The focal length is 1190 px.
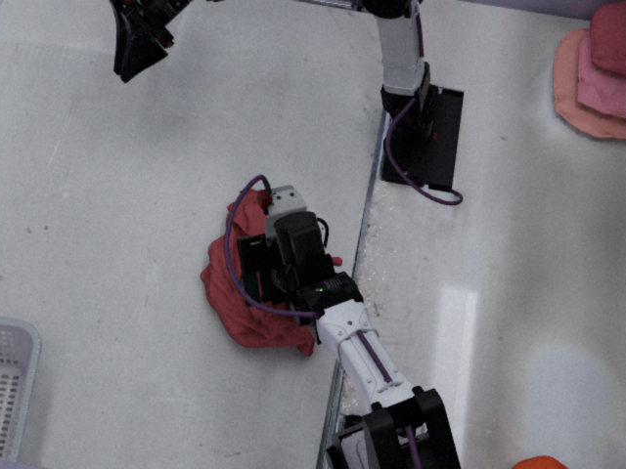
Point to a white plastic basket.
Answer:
(21,337)

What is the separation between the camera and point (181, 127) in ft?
6.586

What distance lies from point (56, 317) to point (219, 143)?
0.402m

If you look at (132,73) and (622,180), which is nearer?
(132,73)

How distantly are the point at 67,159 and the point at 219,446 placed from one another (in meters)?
0.555

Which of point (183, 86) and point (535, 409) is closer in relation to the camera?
point (535, 409)

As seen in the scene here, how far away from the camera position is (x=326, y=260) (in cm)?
153.5

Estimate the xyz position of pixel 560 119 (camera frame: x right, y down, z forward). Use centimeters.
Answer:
(42.4, -19.6, 204.1)

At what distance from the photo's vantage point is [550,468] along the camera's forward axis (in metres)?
1.673

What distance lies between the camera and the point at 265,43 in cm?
209.5

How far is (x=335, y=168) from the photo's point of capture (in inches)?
78.09

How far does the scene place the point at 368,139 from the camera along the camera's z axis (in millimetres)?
2013

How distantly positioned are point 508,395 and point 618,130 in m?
0.516

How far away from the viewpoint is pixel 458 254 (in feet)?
6.271

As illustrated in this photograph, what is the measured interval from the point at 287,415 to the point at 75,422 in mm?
313

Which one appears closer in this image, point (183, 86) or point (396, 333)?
point (396, 333)

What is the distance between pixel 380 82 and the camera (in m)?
2.067

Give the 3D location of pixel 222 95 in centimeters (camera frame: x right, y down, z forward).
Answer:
(-15.5, -23.9, 204.1)
